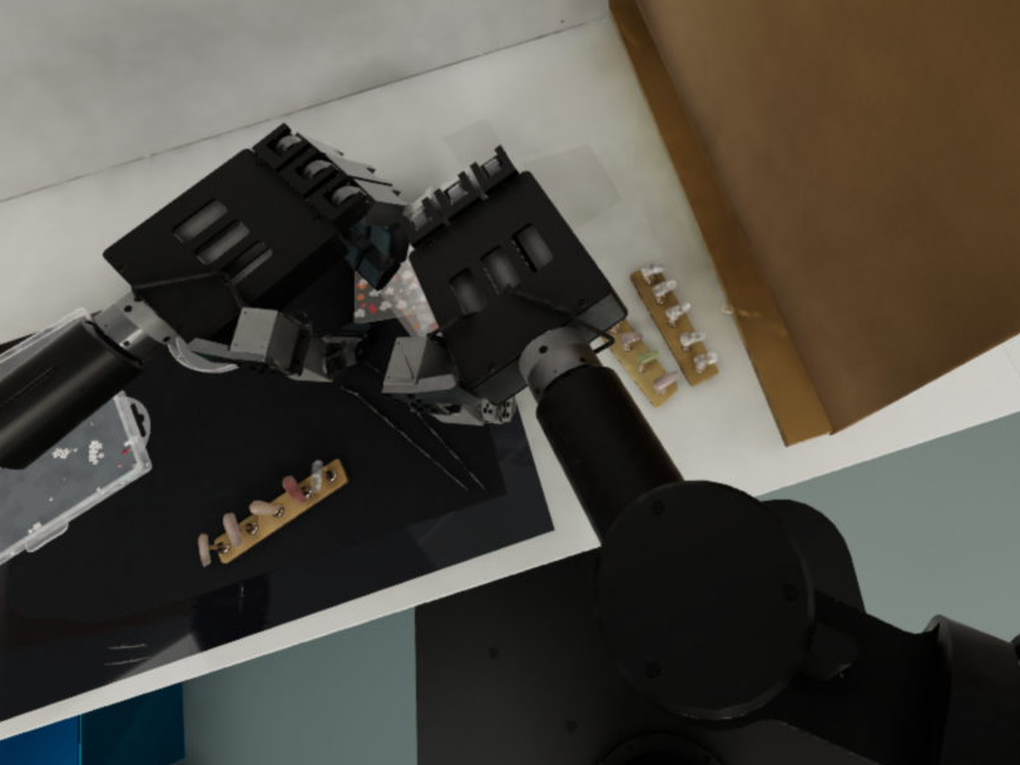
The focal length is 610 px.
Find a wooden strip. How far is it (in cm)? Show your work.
Pixel: (679, 341)
Endpoints: (645, 264), (709, 378)
Apparent span = sqrt((709 - 645)^2 + (378 - 264)^2) = 131 px
Physical span: about 11.0 cm
Depth = focal length * physical span / apparent span = 610 * 11.0 / 131 = 51.2 cm
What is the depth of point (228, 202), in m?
0.432
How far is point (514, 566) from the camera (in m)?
0.469
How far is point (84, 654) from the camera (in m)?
0.470
